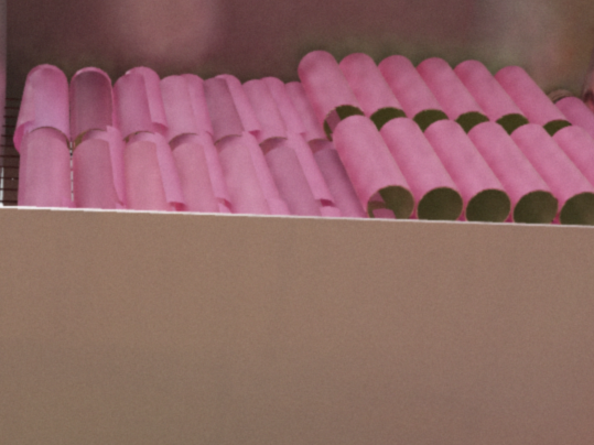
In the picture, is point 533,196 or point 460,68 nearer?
point 533,196

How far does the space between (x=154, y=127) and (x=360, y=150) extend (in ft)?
0.827

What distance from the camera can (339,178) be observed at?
127.5 cm

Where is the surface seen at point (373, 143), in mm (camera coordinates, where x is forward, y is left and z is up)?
(1261, -84, 87)

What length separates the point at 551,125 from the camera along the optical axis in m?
1.482

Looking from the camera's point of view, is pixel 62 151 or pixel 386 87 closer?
pixel 62 151

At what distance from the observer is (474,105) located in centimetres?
139.7

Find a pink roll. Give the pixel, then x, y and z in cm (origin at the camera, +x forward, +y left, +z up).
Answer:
(353, 149), at (126.6, -6.2, 8.1)

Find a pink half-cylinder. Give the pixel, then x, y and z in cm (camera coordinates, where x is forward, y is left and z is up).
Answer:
[45,117], at (131.0, 28.8, 12.1)

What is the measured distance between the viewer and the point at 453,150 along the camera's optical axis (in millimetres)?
1285

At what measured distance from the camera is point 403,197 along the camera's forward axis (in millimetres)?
1230

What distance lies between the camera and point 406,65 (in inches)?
58.34

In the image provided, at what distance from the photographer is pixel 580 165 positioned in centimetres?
131.7

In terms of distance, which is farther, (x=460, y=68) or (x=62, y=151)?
(x=460, y=68)

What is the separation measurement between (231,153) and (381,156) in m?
0.177

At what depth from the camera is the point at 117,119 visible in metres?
1.376

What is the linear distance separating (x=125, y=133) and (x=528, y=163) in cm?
46.0

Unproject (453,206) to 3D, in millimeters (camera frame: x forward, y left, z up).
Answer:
(1233, -168, 17)

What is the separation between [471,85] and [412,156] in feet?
0.878
